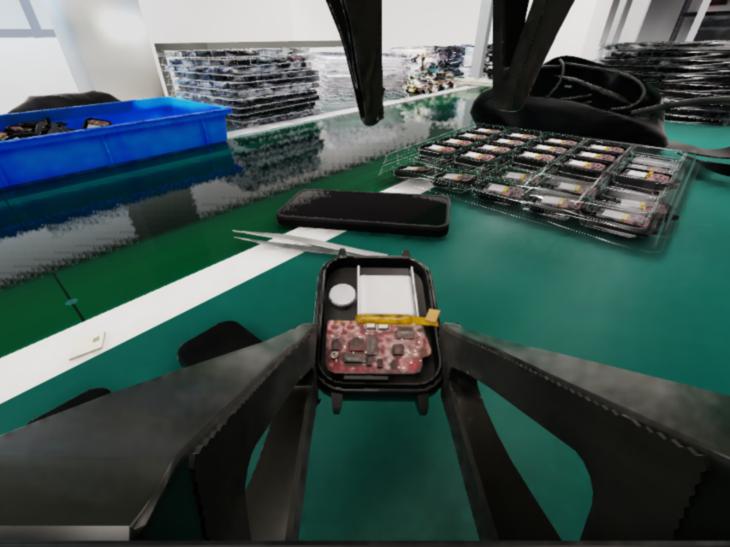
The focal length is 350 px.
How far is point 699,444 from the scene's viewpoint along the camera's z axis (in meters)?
0.029

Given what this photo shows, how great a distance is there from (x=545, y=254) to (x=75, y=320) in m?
0.347

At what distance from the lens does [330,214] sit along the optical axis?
1.069 ft

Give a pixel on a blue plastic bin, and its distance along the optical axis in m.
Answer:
(20, 158), 0.414 m

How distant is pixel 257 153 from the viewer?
1.810 ft

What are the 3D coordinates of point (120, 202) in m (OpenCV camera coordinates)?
(-0.279, -0.080, 0.381)

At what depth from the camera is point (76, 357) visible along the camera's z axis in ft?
0.619

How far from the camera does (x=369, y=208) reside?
13.31 inches

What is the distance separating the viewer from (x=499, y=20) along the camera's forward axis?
13.2cm

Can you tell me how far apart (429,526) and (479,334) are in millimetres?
91

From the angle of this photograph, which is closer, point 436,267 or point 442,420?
point 442,420

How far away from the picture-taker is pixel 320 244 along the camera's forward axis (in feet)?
0.928

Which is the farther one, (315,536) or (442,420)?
(442,420)

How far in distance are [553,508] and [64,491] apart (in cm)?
16.1

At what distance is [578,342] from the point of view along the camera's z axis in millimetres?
206

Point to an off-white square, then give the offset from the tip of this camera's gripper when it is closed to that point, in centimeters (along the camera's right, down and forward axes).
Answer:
[88,343], offset (-16.7, 2.1, 9.8)

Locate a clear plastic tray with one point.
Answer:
(579, 201)

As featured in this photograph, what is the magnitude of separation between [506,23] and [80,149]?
0.554 m

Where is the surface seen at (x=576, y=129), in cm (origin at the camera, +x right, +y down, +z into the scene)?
(29.9, -20.5, 50.5)

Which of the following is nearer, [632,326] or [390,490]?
[390,490]

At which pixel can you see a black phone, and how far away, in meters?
(419, 220), 0.310 meters
